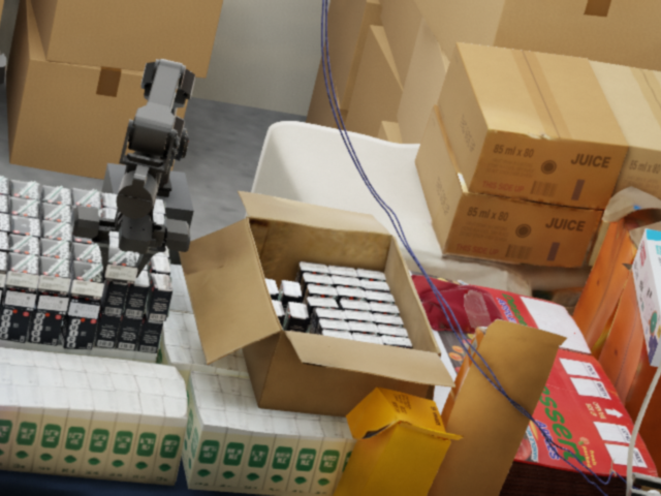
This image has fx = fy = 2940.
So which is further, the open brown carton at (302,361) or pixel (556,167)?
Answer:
pixel (556,167)
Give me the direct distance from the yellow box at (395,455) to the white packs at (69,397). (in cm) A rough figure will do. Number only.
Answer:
52
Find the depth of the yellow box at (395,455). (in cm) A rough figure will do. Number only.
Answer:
461
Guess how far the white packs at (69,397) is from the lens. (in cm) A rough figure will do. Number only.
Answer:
460
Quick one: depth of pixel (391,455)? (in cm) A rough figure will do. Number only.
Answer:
461
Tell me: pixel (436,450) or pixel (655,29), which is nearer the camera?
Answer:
pixel (436,450)
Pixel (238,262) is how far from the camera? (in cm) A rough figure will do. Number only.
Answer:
488
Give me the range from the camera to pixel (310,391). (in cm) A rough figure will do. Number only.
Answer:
472
